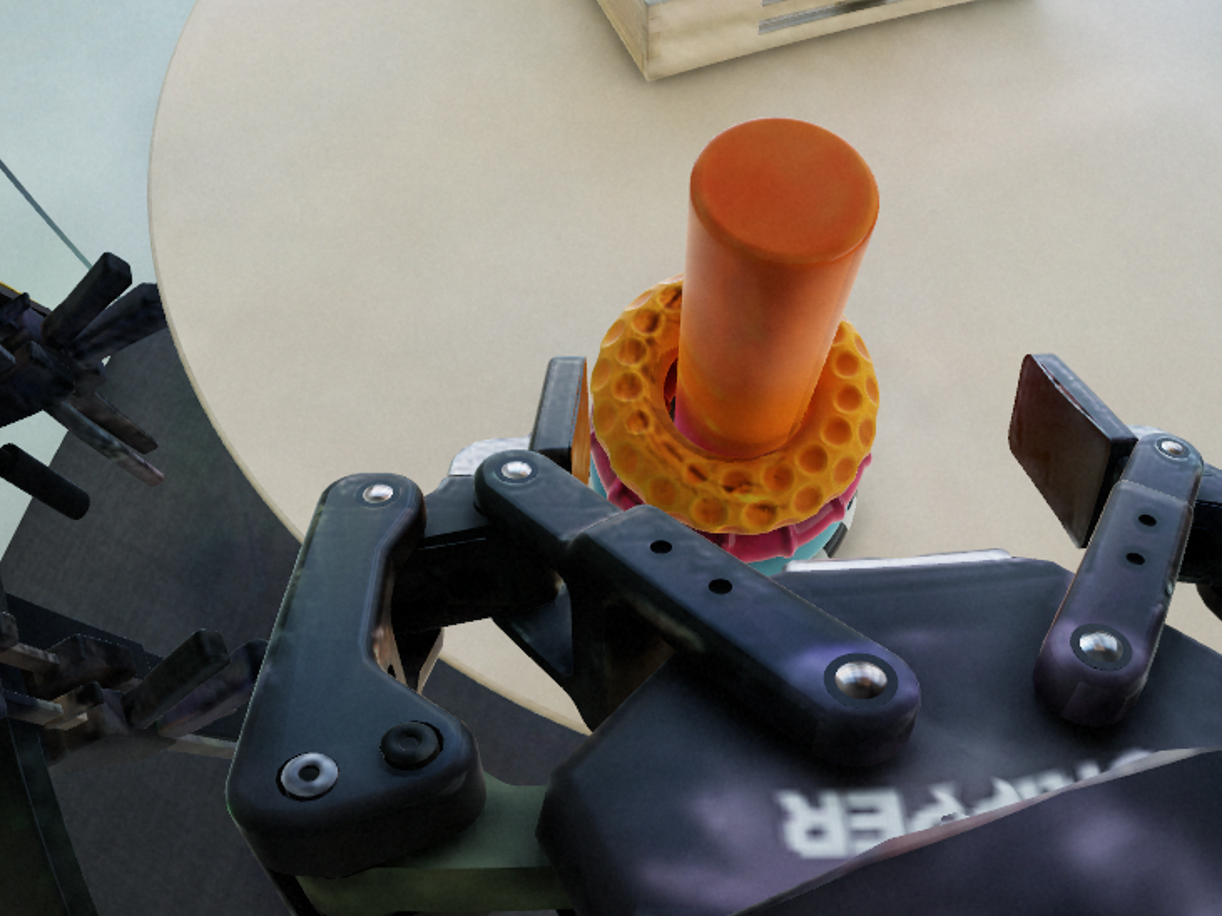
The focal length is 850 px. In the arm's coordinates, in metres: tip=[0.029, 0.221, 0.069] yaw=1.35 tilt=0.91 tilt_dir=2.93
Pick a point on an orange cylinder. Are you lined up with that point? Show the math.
Orange cylinder: pixel (763, 204)
Spot straight below the gripper: (761, 481)
Gap right in the picture ≈ -0.008 m
Gap up in the picture ≈ 0.026 m
Picture right, in the arm's axes = (cos(yaw), sin(yaw)) = (cos(1.35), sin(1.35)) = (0.219, 0.976)
Picture up, in the arm's axes = (-sin(yaw), cos(yaw)) = (-0.976, 0.219)
Move = gap right × picture right + gap up × picture up = -0.008 × (0.219, 0.976) + 0.026 × (-0.976, 0.219) = (-0.027, -0.002) m
Goal = tip + move = (0.029, 0.221) + (-0.027, -0.002) = (0.002, 0.219) m
Distance to move = √((-0.027)² + (-0.002)²) = 0.027 m
Lined up (within 0.02 m)? 0.027 ≥ 0.02, so no
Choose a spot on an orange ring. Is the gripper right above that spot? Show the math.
Orange ring: pixel (641, 365)
Spot straight below the gripper: (761, 481)
Gap right in the picture ≈ -0.033 m
Gap up in the picture ≈ 0.037 m
Picture right, in the arm's axes = (cos(yaw), sin(yaw)) = (cos(1.35), sin(1.35)) = (0.219, 0.976)
Picture up, in the arm's axes = (-sin(yaw), cos(yaw)) = (-0.976, 0.219)
Move = gap right × picture right + gap up × picture up = -0.033 × (0.219, 0.976) + 0.037 × (-0.976, 0.219) = (-0.043, -0.024) m
Goal = tip + move = (0.029, 0.221) + (-0.043, -0.024) = (-0.014, 0.197) m
Distance to move = √((-0.043)² + (-0.024)²) = 0.049 m
Lined up (within 0.02 m)? 0.049 ≥ 0.02, so no
